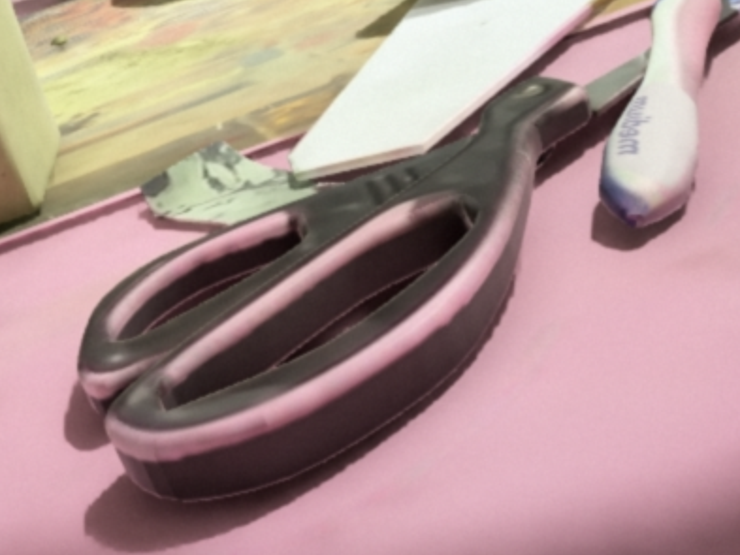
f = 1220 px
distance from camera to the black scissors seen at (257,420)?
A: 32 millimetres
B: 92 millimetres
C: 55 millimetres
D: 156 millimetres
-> D
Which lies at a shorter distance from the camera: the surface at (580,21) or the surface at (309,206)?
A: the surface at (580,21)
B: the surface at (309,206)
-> B
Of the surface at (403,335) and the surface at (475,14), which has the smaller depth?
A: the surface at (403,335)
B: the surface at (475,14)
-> A
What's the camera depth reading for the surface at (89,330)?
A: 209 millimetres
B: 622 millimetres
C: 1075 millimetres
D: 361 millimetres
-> A
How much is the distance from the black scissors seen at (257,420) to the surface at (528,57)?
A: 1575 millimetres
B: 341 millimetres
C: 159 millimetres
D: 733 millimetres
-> C
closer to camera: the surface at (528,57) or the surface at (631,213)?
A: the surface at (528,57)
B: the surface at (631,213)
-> B
